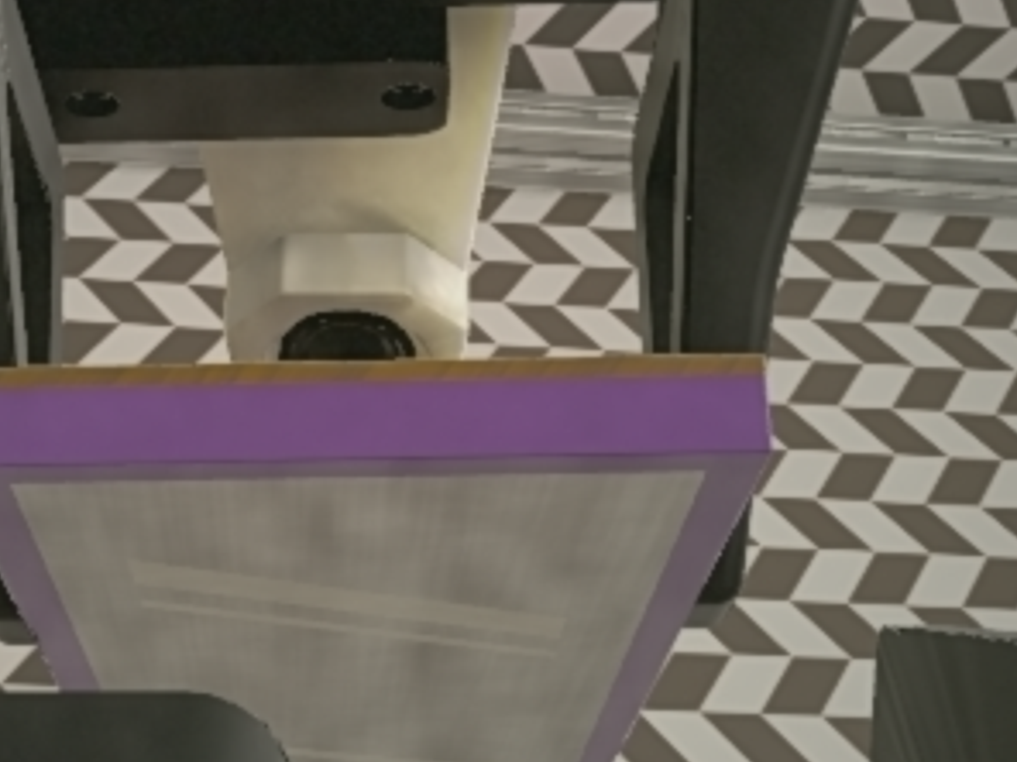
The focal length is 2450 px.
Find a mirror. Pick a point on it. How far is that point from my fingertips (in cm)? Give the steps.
Where the fingertips would meet: pixel (264, 717), depth ≈ 18.4 cm
Mirror: pixel (427, 657), depth ≈ 27.4 cm
Forward = object depth - fingertip depth = 27.4 - 18.4 = 9.0 cm
Right of the fingertips ≈ 1.7 cm
Down from the fingertips ≈ 1.0 cm
Straight-line distance = √(forward² + right² + down²) = √(9.0² + 1.7² + 1.0²) = 9.2 cm
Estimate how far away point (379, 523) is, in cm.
22.4
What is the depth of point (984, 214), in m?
1.01
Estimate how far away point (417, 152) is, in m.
0.35
